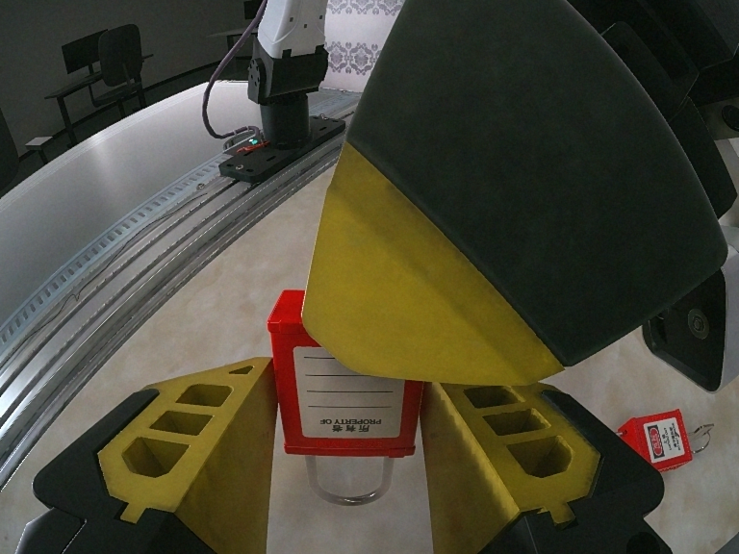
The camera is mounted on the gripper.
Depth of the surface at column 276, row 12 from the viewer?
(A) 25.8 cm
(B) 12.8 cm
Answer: (A) 25.8 cm
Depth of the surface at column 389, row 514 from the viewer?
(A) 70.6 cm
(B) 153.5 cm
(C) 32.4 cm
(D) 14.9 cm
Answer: (D) 14.9 cm
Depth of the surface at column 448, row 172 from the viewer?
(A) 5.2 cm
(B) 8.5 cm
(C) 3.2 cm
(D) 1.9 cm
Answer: (C) 3.2 cm
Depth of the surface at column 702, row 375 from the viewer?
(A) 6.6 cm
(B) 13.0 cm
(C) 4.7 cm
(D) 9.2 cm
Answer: (A) 6.6 cm
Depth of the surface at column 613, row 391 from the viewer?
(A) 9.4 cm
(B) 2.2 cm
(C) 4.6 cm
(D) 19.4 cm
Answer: (D) 19.4 cm
